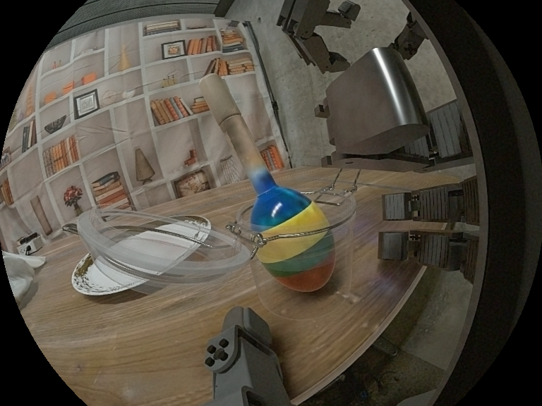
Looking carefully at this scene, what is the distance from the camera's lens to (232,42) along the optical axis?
0.68m

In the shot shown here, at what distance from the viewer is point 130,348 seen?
0.282ft

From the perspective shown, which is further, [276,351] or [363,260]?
[363,260]

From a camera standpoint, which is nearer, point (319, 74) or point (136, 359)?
point (136, 359)

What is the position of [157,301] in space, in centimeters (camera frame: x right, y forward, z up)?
(-11.2, 14.4, -9.7)

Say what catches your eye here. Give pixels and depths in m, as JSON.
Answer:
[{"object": "clear jar", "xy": [147, 258], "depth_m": 0.041}]

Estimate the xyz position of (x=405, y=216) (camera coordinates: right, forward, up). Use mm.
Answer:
(107, 124, -10)

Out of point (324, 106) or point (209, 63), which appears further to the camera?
point (209, 63)

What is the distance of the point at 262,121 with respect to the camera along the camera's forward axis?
2.783 ft

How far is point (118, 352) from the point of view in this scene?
7.9 cm

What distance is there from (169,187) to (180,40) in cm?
67.3

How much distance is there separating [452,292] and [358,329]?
2.294 feet

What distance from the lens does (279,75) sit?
87.1 cm

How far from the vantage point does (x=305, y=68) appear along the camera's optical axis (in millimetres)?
706

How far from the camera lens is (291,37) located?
0.480 ft

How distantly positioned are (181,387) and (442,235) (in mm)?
187

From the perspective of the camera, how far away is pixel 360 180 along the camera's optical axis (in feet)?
1.56

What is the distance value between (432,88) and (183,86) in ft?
2.91
